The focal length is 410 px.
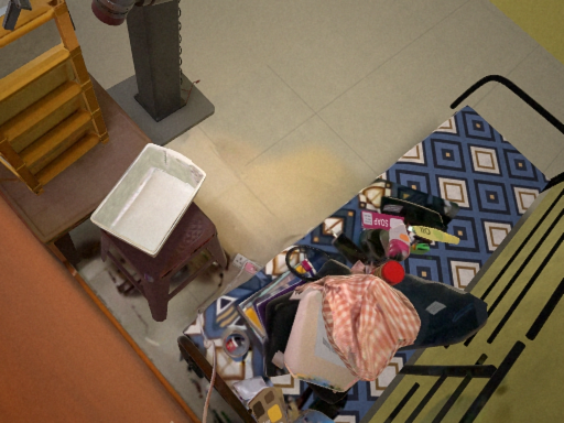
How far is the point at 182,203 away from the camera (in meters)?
1.52

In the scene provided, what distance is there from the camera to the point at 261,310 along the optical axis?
149.7 centimetres

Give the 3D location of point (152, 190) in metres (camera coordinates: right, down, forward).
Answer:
(-0.476, -0.079, 1.514)

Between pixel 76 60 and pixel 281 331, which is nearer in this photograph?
pixel 76 60

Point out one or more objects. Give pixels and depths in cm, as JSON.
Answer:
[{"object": "checked towel", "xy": [372, 312], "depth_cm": 128.1}, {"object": "dark rounded container", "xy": [369, 241], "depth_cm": 169.3}, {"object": "nested white bins", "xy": [140, 198], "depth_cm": 149.2}, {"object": "maroon plastic stool", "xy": [155, 286], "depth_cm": 147.5}]

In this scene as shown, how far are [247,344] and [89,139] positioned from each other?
3.136 ft

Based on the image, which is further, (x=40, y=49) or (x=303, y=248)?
(x=303, y=248)

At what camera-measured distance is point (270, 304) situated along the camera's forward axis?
1478 millimetres

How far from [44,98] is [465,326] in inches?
58.30

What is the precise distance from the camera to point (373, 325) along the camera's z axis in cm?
127.4

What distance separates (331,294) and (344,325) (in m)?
0.10

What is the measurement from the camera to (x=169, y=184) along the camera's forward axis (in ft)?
5.04

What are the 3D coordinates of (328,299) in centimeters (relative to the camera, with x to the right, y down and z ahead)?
(14.9, 28.0, 131.5)

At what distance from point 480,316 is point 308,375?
0.59 meters

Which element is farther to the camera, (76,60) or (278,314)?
(278,314)

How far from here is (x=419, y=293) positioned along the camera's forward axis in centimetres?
151.6

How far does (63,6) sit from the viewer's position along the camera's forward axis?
1031mm

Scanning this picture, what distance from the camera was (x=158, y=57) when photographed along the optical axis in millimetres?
1758
